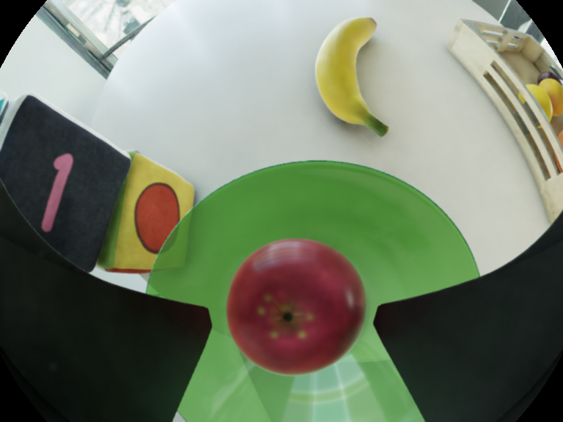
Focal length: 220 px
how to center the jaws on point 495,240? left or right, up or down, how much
Right 19.0 cm; up 0.8 cm.

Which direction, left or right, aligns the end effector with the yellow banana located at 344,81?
Right.

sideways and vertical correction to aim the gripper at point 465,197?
Right 15.5 cm; up 4.2 cm.

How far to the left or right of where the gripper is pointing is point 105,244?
Left 10.9 cm.

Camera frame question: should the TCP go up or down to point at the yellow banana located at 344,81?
Up.

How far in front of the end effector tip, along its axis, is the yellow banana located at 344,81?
9.4 cm.

